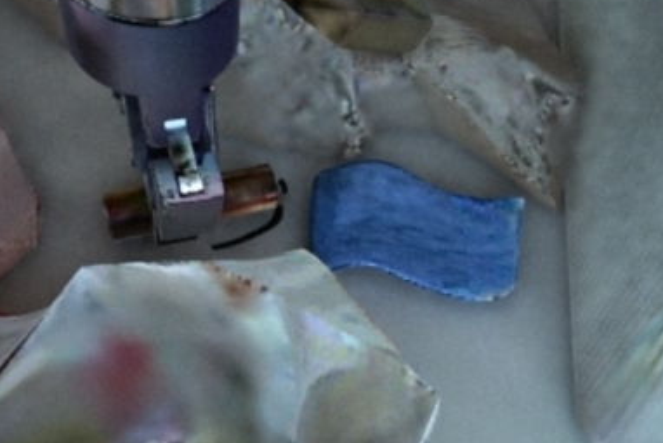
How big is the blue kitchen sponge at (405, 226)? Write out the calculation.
Physical size ≈ 11.6 cm
Edge pixels: (311, 206), (518, 251)
Size in the image = √((518 − 311)² + (251 − 206)²) = 212 px
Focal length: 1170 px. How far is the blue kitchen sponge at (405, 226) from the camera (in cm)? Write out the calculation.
Distance = focal length × physical size ÷ size in the image = 1170 × 11.6 ÷ 212 = 64.0 cm
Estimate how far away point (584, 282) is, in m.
0.635
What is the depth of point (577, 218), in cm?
65.9
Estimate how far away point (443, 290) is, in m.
0.628
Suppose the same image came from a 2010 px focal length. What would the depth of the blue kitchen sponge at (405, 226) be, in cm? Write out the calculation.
Distance = focal length × physical size ÷ size in the image = 2010 × 11.6 ÷ 212 = 110.0 cm
